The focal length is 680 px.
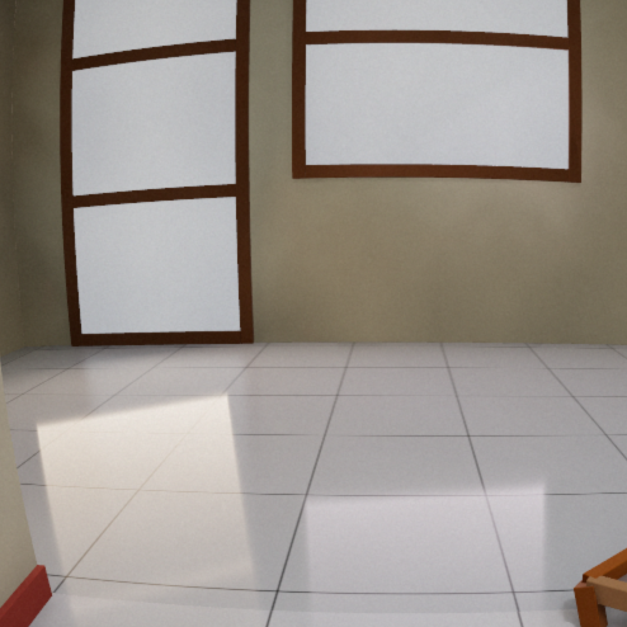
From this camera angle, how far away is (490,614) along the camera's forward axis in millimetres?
959

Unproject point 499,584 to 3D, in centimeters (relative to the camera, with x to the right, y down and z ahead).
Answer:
(31.2, 45.8, 104.7)

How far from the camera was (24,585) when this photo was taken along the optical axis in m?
0.975

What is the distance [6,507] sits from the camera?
97.2cm

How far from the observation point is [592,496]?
1.364m

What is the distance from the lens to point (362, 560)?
1.162 meters

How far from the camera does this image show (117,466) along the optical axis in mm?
1660

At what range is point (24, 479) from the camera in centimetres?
158.2

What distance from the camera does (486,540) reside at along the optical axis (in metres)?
1.208

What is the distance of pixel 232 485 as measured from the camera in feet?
5.004
